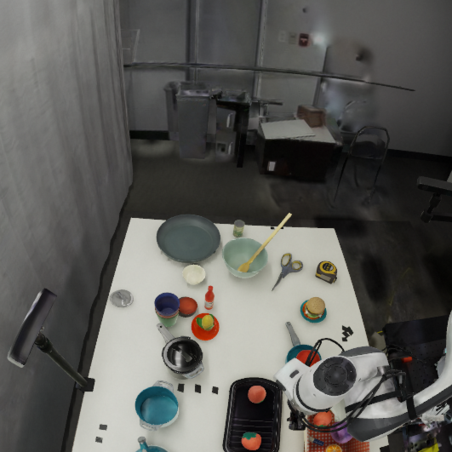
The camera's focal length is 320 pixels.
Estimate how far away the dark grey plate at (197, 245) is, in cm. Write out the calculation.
Real span ≈ 25.7 cm
Opposite edges: (156, 238), (220, 238)
Span in the image = 220 − 156 = 64 px
Distance from the camera = focal length × real span ÷ span in the image = 320 × 25.7 ÷ 64 = 128.5 cm
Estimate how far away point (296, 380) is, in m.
0.520
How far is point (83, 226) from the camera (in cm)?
159.7
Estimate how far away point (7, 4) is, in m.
0.730
